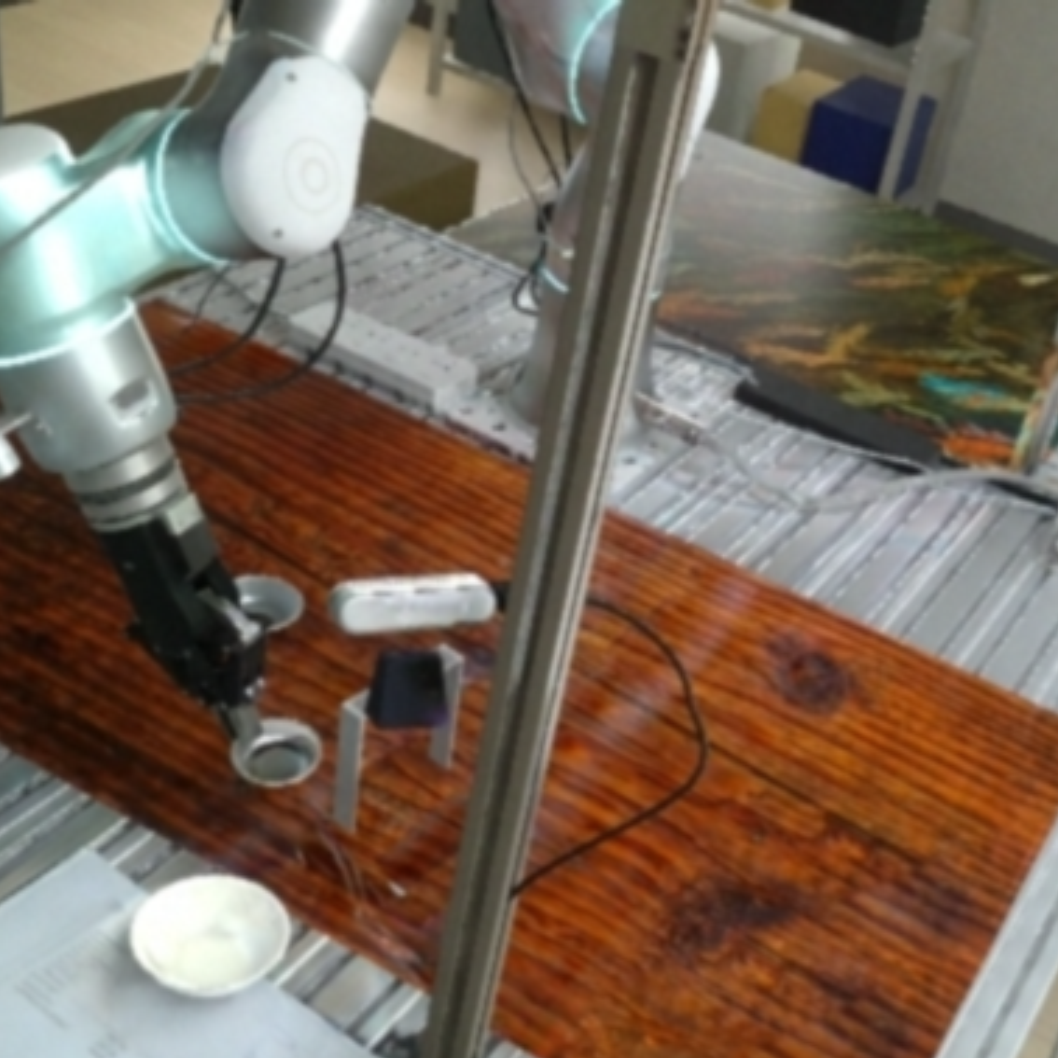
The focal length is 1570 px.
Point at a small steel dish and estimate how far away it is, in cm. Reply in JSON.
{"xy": [261, 762], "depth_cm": 116.1}
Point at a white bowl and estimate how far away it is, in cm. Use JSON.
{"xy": [228, 916], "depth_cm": 108.0}
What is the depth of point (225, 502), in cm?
148.5
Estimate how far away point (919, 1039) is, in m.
1.125
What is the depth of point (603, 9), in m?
1.458
